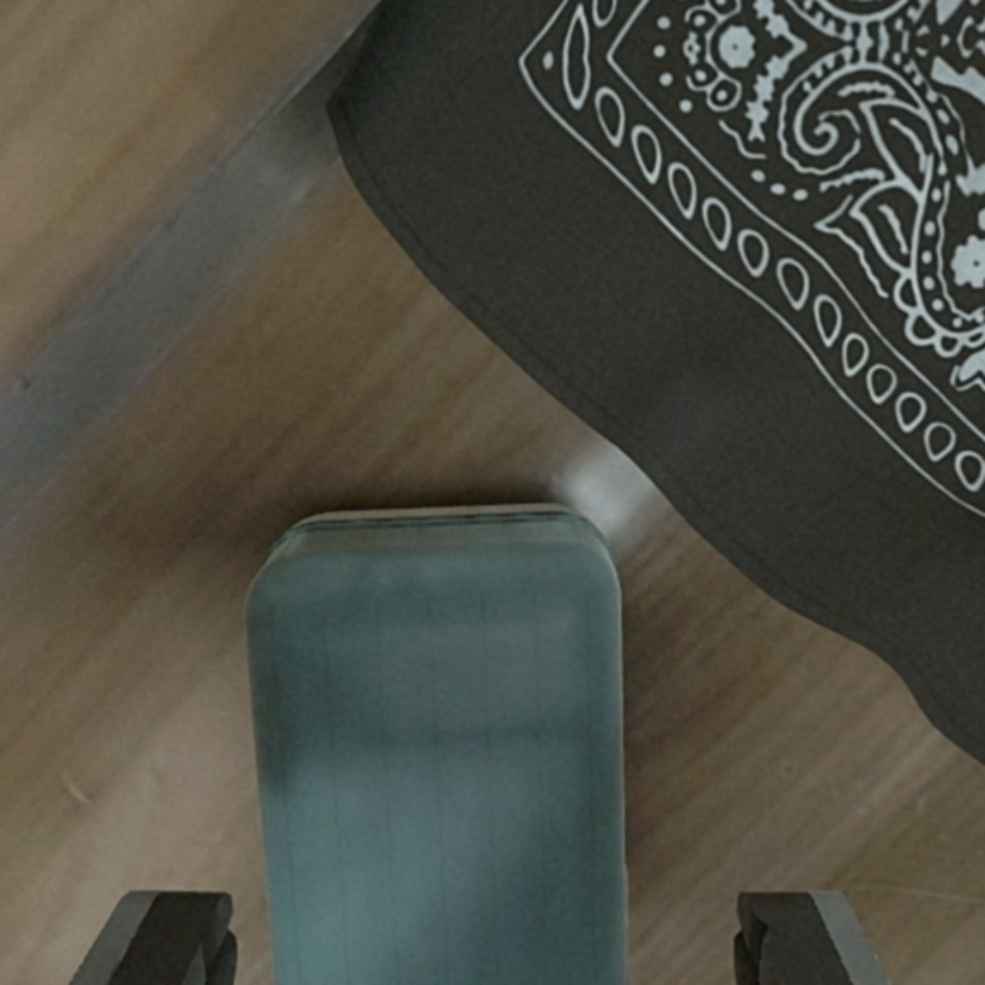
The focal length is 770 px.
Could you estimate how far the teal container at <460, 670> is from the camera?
0.140 metres
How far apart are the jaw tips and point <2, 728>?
0.140 metres
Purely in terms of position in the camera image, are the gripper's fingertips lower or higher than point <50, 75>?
lower
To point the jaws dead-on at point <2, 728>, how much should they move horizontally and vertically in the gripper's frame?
0.121 metres left; 0.014 metres down
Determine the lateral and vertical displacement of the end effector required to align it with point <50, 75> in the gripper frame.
0.097 metres left; 0.137 metres up
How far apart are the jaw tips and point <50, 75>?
0.189 metres
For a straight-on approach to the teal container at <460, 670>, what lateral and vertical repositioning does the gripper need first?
0.005 metres left; 0.026 metres up
